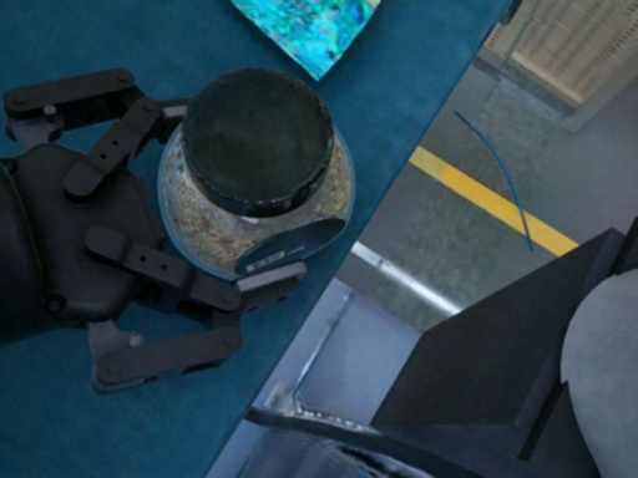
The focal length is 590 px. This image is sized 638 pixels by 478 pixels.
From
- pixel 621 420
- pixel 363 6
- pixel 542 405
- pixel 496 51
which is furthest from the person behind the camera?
pixel 496 51

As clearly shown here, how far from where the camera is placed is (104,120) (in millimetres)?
293

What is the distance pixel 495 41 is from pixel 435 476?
1046 millimetres

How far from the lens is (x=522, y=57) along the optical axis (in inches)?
48.26

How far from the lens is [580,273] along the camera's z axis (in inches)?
14.58

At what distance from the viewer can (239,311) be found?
10.25 inches

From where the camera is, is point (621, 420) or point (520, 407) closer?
point (621, 420)

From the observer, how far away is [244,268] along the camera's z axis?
11.36 inches

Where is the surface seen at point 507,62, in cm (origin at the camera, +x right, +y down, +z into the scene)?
(40.3, -37.6, 125.7)

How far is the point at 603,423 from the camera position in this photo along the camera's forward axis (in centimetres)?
29.7

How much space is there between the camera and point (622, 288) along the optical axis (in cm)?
32.2

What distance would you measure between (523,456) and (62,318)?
24.0 centimetres

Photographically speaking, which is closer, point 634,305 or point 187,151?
point 187,151

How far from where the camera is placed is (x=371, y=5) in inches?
14.64

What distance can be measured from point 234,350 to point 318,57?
0.197m

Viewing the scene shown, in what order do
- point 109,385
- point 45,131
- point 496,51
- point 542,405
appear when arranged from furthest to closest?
point 496,51 > point 542,405 > point 45,131 > point 109,385

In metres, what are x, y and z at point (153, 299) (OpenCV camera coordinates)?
(-0.074, 0.027, 0.266)

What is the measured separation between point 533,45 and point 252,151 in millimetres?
1101

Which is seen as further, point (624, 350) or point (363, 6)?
point (363, 6)

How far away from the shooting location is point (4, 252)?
0.670 ft

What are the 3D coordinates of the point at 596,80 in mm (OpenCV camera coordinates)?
(547, -314, 1163)

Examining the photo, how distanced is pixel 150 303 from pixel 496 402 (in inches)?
8.90

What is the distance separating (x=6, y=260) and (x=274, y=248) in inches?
4.52
